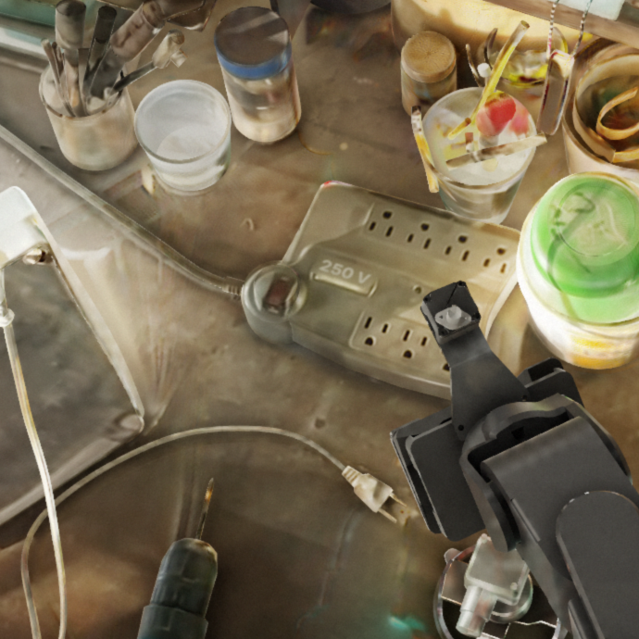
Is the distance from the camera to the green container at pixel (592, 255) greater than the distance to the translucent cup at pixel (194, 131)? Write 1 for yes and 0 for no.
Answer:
0
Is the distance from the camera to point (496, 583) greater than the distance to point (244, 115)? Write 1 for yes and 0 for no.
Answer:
0
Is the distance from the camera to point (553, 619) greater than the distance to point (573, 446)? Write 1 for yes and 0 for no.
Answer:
1
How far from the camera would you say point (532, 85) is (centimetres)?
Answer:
124 cm
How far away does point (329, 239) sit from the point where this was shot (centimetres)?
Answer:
126 cm
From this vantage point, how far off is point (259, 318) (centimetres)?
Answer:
124 cm
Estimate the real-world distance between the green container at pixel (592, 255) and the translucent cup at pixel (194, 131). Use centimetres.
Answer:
34 cm
